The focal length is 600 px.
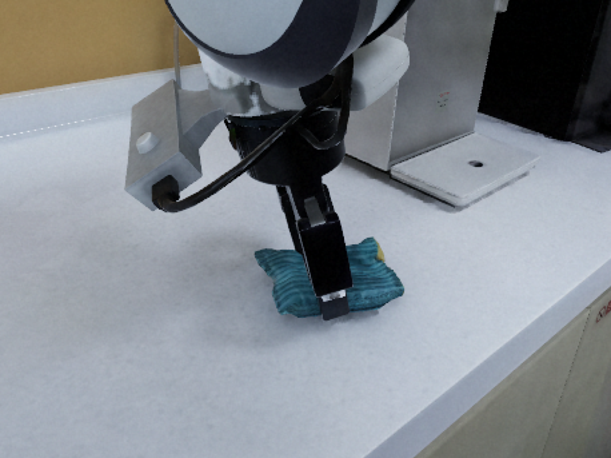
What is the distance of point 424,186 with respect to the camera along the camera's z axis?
0.650 m

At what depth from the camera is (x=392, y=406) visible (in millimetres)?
403

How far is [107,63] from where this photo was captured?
2.640ft

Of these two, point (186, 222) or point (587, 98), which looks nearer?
point (186, 222)

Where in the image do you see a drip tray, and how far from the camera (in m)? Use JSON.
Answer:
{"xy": [442, 171], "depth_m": 0.671}

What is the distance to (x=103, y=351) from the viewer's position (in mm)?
437

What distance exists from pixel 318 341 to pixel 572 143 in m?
0.572

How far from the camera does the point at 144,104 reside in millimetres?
426

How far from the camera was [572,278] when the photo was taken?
0.542 m

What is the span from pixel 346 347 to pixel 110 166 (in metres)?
0.388

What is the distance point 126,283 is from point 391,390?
0.236m

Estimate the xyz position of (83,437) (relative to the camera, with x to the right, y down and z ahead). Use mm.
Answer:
(-133, 125, 374)

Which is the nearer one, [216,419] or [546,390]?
[216,419]

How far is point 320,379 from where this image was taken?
1.383ft

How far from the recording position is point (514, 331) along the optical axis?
0.474 metres

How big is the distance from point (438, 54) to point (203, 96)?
356mm

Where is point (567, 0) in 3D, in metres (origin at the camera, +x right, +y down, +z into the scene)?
(0.348, -0.302, 0.756)

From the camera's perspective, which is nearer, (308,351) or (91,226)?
(308,351)
